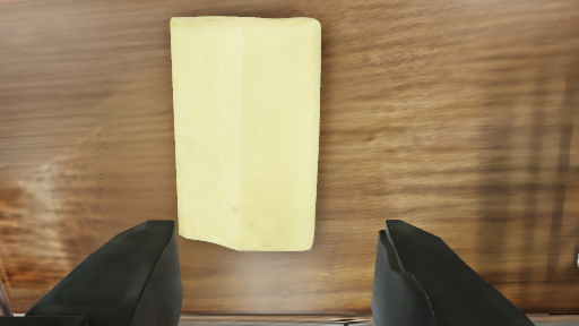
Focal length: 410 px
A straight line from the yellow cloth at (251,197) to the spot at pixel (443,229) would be 9.3 cm long.
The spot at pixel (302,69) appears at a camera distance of 16.9 cm.
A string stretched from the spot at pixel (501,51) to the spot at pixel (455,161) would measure 4.9 cm.
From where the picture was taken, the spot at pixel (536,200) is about 18.6 cm away.
